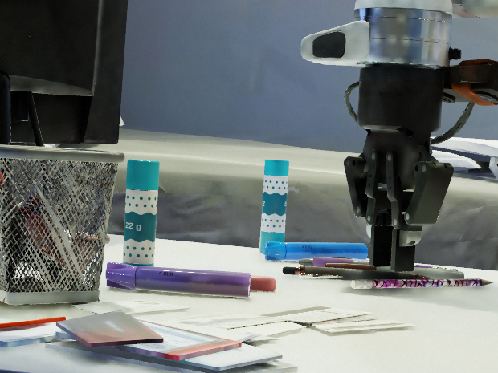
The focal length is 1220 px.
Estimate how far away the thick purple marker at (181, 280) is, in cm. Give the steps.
Physical size ~ 11.7 cm
Opposite edges: (105, 274), (250, 286)
Apparent size = sqrt((250 - 105)**2 + (286 - 274)**2) = 145 px
Depth = focal length * physical size / apparent size = 1220 * 11.7 / 145 = 98.4 cm
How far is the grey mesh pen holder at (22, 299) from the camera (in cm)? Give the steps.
Physical size ~ 11.2 cm
Opposite edges: (35, 303), (43, 146)
Apparent size = sqrt((43 - 35)**2 + (303 - 146)**2) = 157 px
Depth = focal length * physical size / apparent size = 1220 * 11.2 / 157 = 87.0 cm
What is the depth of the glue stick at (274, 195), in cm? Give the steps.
Physical size ~ 7.9 cm
Opposite edges: (272, 232), (277, 159)
Apparent size = sqrt((277 - 272)**2 + (232 - 159)**2) = 73 px
Depth = focal length * physical size / apparent size = 1220 * 7.9 / 73 = 132.0 cm
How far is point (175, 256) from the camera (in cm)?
125.9
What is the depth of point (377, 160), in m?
1.097
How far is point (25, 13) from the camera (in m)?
1.194
